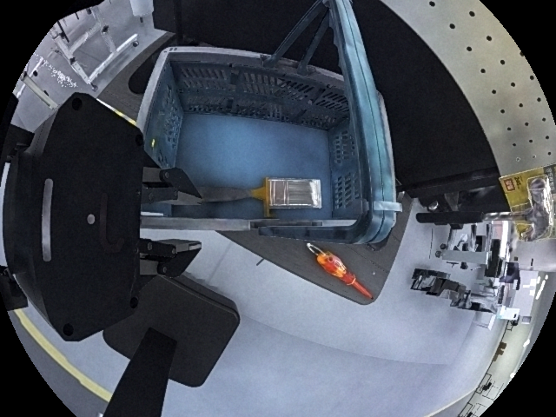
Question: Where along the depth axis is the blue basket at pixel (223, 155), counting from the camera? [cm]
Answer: 31.1

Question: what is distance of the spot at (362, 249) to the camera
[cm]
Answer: 38.7

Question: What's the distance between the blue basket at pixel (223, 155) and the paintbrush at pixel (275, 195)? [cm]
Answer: 10.7

